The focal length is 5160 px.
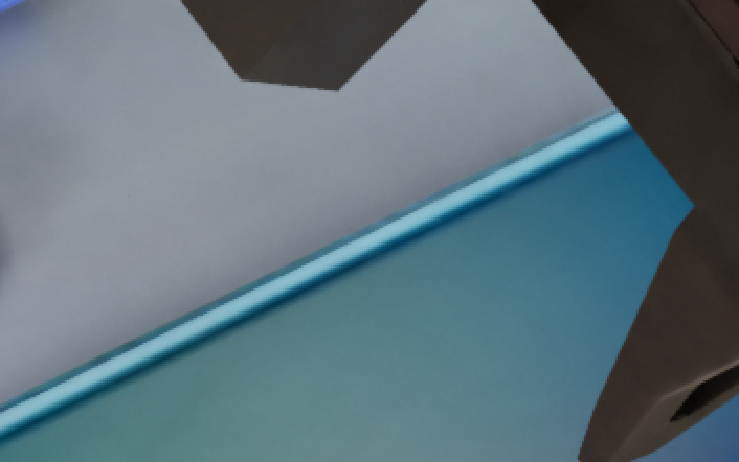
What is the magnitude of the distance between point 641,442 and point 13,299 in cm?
18.6

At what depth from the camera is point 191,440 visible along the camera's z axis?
2.819 ft

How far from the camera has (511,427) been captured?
0.858 meters

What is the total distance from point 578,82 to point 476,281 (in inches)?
2.28

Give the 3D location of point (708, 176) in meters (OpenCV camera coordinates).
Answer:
(0.044, -0.007, 0.676)

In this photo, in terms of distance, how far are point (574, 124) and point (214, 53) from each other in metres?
0.071

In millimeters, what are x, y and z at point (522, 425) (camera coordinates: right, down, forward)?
(25, 32, 858)

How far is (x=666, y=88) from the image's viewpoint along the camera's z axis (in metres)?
0.679

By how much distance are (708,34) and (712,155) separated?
0.054 ft

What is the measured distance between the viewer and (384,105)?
36.11 inches

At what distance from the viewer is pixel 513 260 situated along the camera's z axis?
2.884 feet

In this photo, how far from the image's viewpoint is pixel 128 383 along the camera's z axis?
2.844 ft

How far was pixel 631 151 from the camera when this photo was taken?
89.2 cm

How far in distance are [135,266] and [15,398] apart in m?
0.043

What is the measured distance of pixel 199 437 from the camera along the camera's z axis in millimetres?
859

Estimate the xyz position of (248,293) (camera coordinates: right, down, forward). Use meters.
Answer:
(-0.021, 0.011, 0.877)

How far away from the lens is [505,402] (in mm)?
861

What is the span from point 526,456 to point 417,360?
0.027 meters
